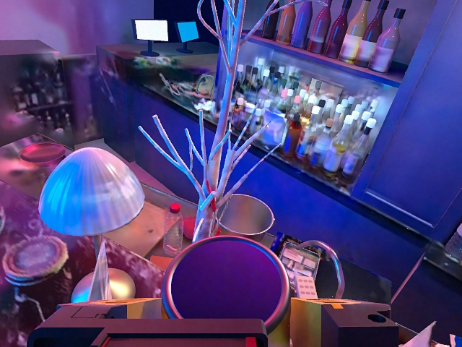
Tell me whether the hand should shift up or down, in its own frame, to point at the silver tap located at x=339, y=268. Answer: Down
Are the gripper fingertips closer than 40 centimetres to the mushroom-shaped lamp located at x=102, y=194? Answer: Yes
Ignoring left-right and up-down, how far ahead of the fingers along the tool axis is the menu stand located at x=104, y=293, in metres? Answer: 0.250 metres
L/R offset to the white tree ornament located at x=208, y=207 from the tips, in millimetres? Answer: 28 millimetres left
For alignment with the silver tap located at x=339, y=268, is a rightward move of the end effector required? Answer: Yes
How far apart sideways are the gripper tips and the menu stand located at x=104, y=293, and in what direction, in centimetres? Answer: 17.5 centimetres left
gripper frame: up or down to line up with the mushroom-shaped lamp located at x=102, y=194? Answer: Up
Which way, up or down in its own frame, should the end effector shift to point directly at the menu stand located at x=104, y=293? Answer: Down
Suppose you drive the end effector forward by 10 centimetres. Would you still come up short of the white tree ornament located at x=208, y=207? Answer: Yes
